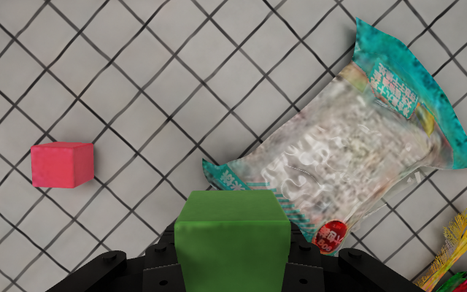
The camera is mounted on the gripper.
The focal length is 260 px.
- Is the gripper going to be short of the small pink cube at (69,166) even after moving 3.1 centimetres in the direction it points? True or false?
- true
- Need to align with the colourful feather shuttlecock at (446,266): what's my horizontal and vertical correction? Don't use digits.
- right: twenty-one centimetres, down: eight centimetres
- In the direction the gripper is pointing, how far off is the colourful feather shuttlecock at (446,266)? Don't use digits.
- ten centimetres
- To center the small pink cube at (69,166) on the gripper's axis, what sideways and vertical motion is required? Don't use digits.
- left: fourteen centimetres, up: two centimetres
